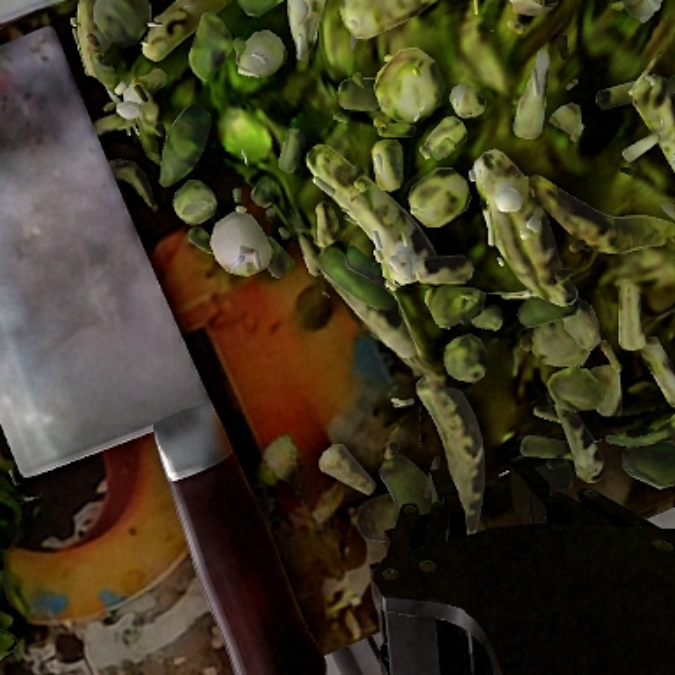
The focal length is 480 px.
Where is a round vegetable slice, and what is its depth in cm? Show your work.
Location: (254, 251)
Edges: (220, 220), (260, 270)
Span in pixels = √((260 − 220)² + (270 − 220)²) = 64 px
True span ≈ 2.8 cm
Depth = focal length × true span / span in pixels = 480 × 2.8 / 64 = 21.0 cm
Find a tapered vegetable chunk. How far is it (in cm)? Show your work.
Location: (339, 455)
Edges: (326, 450), (363, 493)
Span in pixels = √((363 − 326)² + (493 − 450)²) = 57 px
True span ≈ 2.6 cm
Depth = focal length × true span / span in pixels = 480 × 2.6 / 57 = 21.9 cm
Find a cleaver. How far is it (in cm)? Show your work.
Location: (9, 120)
Edges: (7, 438), (192, 358)
Span in pixels = √((192 − 7)² + (438 − 358)²) = 202 px
True span ≈ 8.9 cm
Depth = focal length × true span / span in pixels = 480 × 8.9 / 202 = 21.1 cm
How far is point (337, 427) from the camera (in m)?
0.21
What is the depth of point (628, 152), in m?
0.16
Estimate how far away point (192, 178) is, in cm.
21.1
